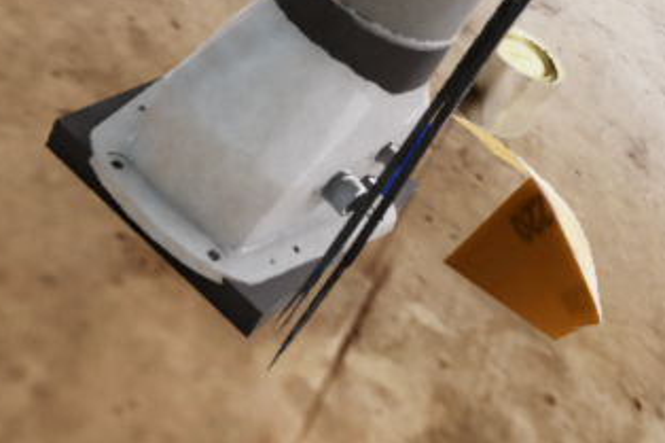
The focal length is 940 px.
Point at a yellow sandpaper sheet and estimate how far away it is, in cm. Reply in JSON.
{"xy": [534, 255], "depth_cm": 66.7}
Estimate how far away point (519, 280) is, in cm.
66.5
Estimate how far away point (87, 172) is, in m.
0.559
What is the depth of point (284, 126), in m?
0.532
